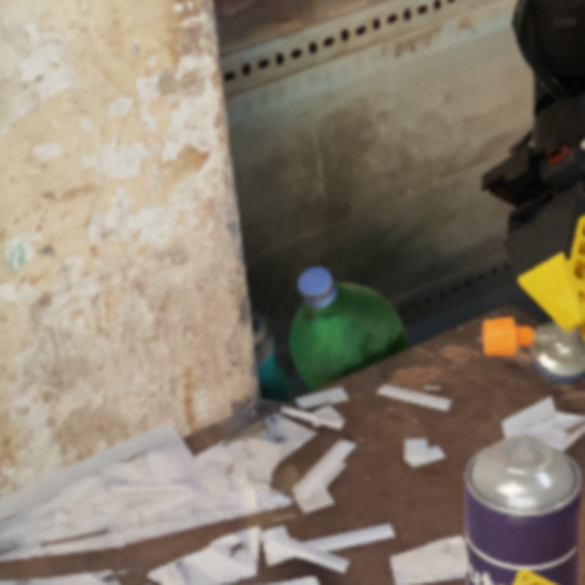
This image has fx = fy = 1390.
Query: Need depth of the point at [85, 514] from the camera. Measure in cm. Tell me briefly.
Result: 100.7 cm or so.
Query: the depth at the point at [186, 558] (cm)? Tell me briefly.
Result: Maybe 97.2 cm.
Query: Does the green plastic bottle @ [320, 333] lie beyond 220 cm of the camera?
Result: No
